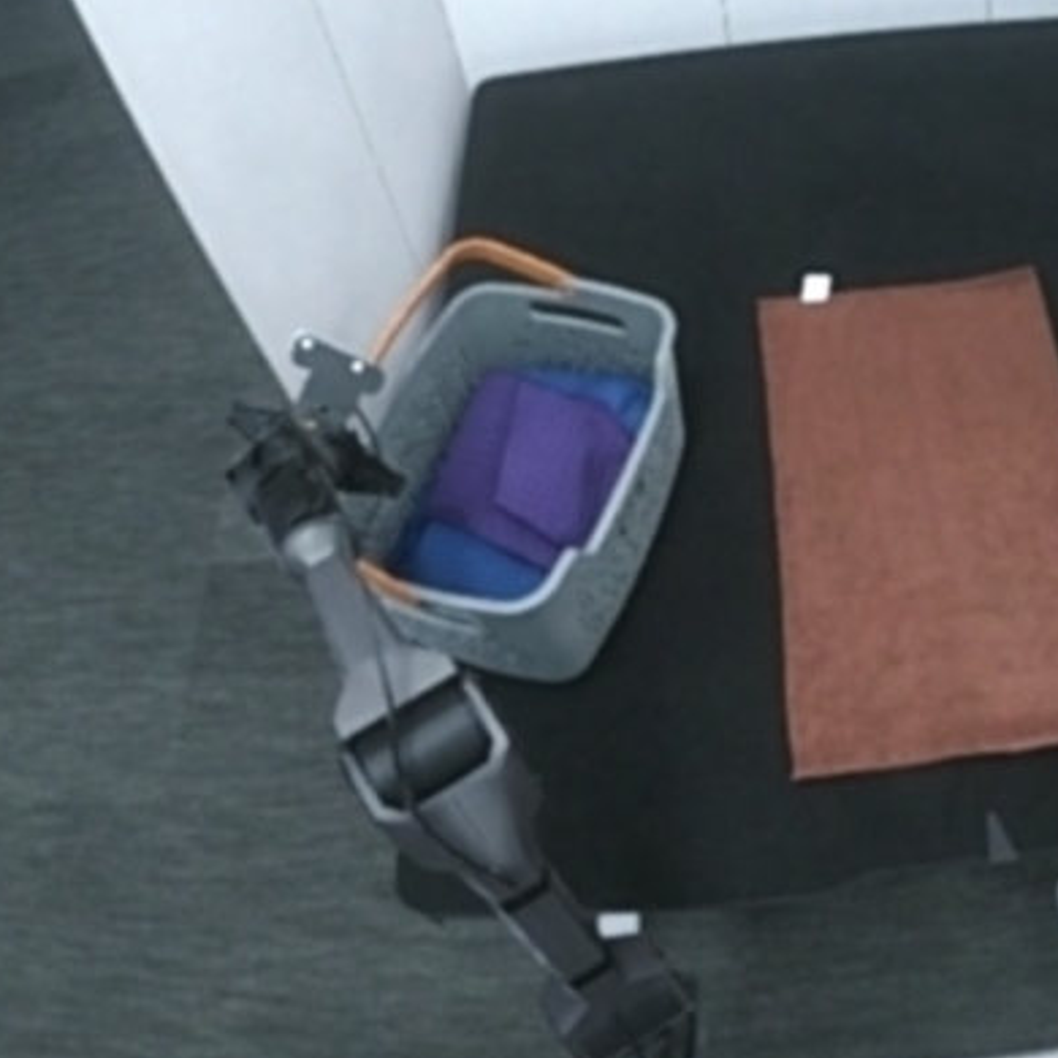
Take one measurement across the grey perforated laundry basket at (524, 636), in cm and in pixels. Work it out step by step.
Real span ~ 30.2 cm
Opposite edges: (374, 415), (658, 515)
Span in the image = sqrt((658 - 374)**2 + (515 - 415)**2) = 301 px
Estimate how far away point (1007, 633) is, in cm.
110.3
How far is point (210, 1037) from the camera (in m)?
1.574
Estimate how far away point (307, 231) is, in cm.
114.5
